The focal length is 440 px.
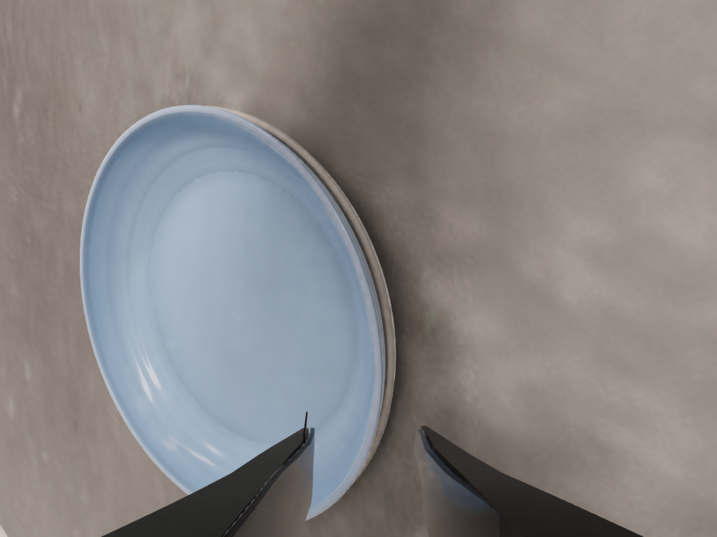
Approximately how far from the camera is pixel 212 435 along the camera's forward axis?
250mm

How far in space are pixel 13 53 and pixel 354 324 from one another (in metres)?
0.318

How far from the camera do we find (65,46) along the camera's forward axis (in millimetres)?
273

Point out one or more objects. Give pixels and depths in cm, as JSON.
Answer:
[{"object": "blue plate", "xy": [205, 257], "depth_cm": 23.1}]

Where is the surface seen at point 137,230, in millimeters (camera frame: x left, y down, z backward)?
(127, -22, -250)

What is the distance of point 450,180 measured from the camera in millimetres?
166

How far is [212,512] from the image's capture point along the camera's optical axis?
6.9 cm

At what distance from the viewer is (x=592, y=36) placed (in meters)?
0.135

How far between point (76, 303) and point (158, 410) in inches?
4.90

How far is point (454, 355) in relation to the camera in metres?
0.178

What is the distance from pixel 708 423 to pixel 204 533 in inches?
6.07

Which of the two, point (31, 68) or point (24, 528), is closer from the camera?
point (31, 68)

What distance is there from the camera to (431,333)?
0.182 m

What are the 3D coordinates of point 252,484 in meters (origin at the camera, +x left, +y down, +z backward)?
(0.020, 0.040, -0.081)

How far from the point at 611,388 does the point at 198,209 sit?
0.659 ft

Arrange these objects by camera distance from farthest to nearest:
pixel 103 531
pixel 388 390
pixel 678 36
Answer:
1. pixel 103 531
2. pixel 388 390
3. pixel 678 36

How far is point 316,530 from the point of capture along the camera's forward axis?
0.238 m

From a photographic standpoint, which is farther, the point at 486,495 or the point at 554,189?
the point at 554,189
